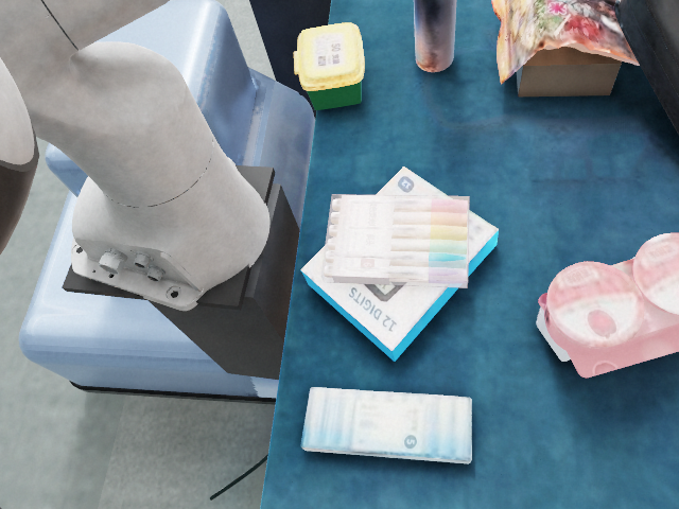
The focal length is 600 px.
Query: distance the flat pack at (402, 429) and the yellow lidded container at (331, 56)
Result: Somewhere around 16.2 inches.
Query: Looking at this photo, what's the depth of the spot at (102, 209)?
Result: Maybe 22.3 inches.
Query: The yellow lidded container at (331, 56) vs the flat pack at (402, 429): is the first one farther from the camera? (yes/no)
Result: Yes.
Query: I wonder if the spot at (100, 105) is further away from the camera than the spot at (212, 336). (yes/no)
Result: No.
Query: Compare the depth of the spot at (212, 374) and the spot at (636, 374); which is closer to the camera?
Result: The spot at (636, 374), by the look of it.
